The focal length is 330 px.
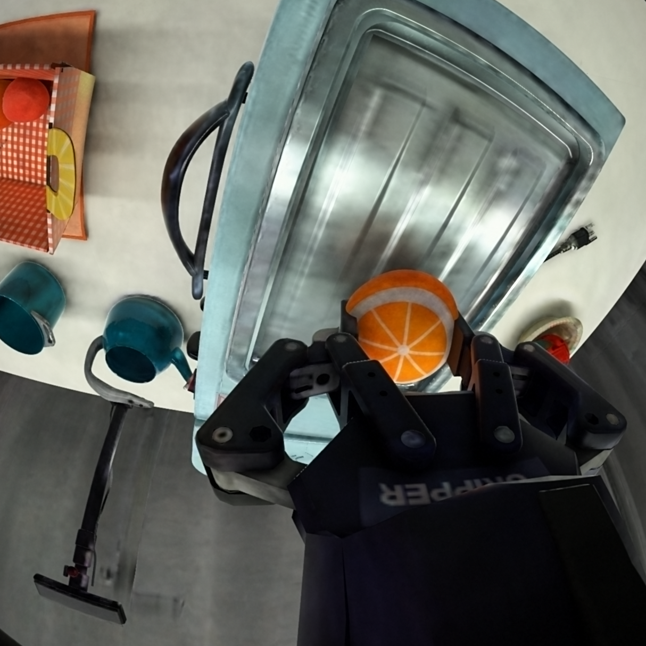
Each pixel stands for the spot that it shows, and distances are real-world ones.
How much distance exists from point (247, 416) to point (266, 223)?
8.7 centimetres

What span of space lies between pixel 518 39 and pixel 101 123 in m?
0.363

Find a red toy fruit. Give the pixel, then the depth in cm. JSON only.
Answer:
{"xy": [24, 105], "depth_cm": 17.3}

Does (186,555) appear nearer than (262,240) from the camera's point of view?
No

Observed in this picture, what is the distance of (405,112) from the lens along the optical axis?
4.69 inches

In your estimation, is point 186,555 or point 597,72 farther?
point 186,555

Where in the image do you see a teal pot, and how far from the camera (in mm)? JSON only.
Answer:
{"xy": [14, 307], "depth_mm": 362}

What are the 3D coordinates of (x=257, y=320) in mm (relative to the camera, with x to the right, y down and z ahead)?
(-36, -2, 183)

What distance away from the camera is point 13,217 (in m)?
0.235

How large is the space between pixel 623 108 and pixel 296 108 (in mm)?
476

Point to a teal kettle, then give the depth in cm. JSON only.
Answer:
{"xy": [132, 354], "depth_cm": 46.6}

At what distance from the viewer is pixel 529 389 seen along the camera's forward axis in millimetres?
127

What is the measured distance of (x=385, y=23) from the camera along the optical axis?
9.1cm

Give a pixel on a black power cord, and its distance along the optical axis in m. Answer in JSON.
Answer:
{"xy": [579, 241], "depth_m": 0.376}

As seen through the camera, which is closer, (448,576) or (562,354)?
(448,576)

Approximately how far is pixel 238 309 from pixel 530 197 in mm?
170

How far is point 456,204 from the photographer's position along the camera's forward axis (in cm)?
15.0

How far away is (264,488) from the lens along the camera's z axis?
3.12 inches

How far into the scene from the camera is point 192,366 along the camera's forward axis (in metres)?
0.514

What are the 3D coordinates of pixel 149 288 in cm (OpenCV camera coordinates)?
(-23.0, -4.6, 40.3)

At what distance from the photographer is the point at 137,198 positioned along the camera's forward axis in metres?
0.317
